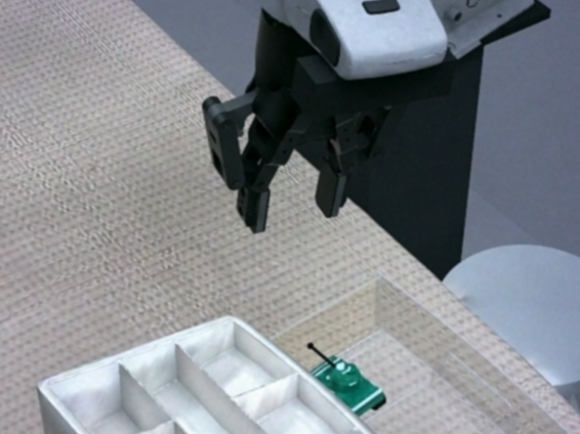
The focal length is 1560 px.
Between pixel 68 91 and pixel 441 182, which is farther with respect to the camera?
pixel 441 182

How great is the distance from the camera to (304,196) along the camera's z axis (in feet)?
4.601

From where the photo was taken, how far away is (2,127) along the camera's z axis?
4.830 feet

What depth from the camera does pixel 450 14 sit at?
5.030ft

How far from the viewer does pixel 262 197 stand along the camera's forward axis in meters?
0.988

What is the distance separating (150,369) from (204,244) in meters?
0.393

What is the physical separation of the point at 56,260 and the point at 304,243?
21.4cm

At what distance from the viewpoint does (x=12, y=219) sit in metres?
1.379

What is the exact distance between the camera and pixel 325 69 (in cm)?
86.1

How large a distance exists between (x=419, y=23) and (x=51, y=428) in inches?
12.64

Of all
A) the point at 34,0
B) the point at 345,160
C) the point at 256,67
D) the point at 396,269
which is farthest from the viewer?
the point at 34,0

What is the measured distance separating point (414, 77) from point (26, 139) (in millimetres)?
661

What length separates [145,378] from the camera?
97.3 centimetres

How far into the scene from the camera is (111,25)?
1.593 metres

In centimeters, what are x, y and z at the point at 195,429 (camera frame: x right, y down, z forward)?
(-5.9, 13.1, 96.5)

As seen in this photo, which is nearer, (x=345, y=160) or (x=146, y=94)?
(x=345, y=160)

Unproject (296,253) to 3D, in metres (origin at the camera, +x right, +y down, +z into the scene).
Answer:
(0.006, 0.031, 1.349)

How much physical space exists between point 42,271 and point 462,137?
535 millimetres

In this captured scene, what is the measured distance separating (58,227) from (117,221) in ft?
0.168

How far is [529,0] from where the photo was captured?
1.606 meters

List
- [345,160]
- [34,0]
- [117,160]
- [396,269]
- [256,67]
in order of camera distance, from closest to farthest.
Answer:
[256,67]
[345,160]
[396,269]
[117,160]
[34,0]

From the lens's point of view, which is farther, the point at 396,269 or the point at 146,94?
the point at 146,94

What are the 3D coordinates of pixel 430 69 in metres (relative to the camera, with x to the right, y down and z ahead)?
(0.079, -0.083, 0.881)
